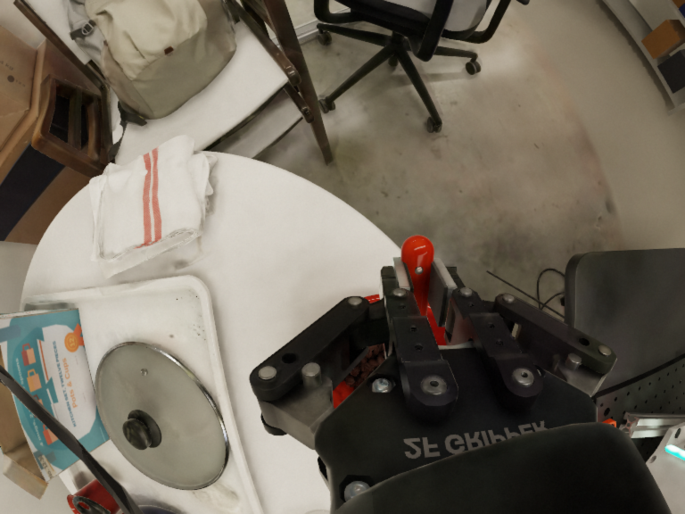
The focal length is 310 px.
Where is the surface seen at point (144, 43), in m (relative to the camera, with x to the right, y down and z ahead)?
(-0.376, -0.406, 0.396)

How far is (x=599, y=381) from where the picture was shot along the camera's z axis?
0.07 metres

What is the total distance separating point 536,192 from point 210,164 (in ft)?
3.99

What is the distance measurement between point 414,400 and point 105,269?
16.59 inches

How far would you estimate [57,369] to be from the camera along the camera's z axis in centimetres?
28.6

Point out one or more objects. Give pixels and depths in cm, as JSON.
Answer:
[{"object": "white towel", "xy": [153, 202], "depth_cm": 31.2}, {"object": "backpack", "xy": [193, 46], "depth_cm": 45.7}, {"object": "white cloth", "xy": [200, 181], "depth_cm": 32.3}, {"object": "glass pot lid", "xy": [185, 415], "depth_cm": 32.0}]

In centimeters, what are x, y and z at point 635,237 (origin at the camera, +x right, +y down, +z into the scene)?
(147.2, -9.6, 103.6)

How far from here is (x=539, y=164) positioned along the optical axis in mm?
1074

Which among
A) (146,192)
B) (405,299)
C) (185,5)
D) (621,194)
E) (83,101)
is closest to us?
(405,299)

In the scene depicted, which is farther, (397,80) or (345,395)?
(397,80)

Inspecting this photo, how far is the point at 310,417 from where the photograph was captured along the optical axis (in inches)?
3.01

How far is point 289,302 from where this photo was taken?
0.35 metres

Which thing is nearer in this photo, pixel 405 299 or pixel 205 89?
pixel 405 299

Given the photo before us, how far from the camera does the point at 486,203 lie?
108.0 cm

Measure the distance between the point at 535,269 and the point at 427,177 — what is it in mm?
577

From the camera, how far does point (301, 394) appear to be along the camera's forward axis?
0.276 ft

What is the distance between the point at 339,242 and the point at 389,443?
28.9cm

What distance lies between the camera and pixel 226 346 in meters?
0.35
